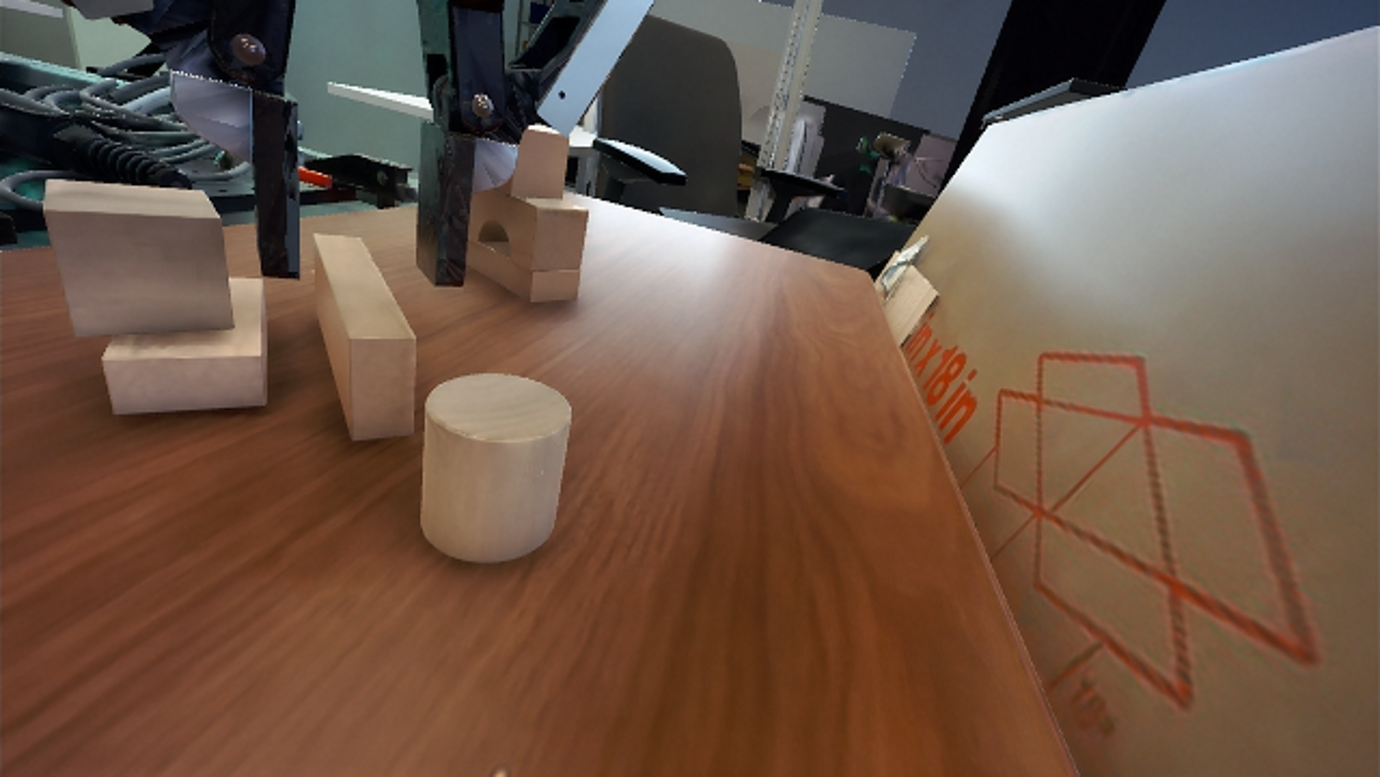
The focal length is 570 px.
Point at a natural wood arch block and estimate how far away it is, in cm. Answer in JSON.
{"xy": [548, 242], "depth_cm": 25.8}
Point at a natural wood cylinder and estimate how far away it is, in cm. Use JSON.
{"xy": [507, 443], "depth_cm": 10.5}
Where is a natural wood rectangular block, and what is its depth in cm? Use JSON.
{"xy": [175, 380], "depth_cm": 13.5}
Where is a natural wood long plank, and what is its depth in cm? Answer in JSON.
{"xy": [378, 370], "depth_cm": 13.8}
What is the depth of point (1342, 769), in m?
0.086
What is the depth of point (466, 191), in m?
0.138
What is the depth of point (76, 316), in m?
0.129
